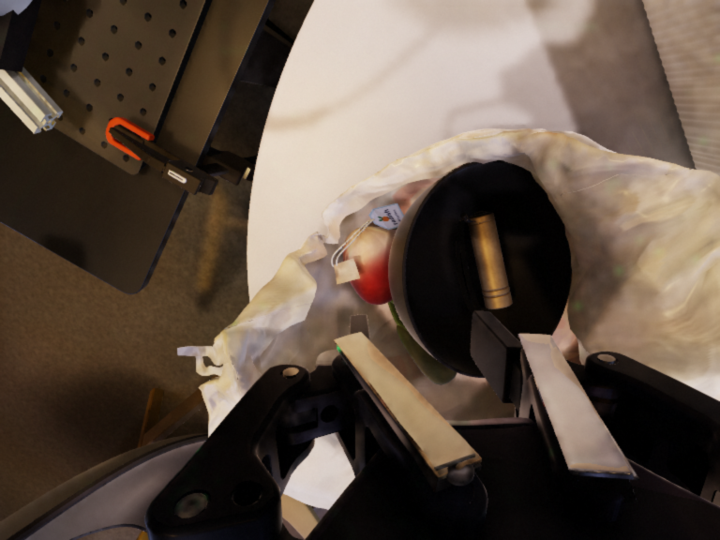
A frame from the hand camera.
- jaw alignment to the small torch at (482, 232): 4 in to the right, 0 in up
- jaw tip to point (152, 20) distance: 15 in
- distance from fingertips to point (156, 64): 14 in
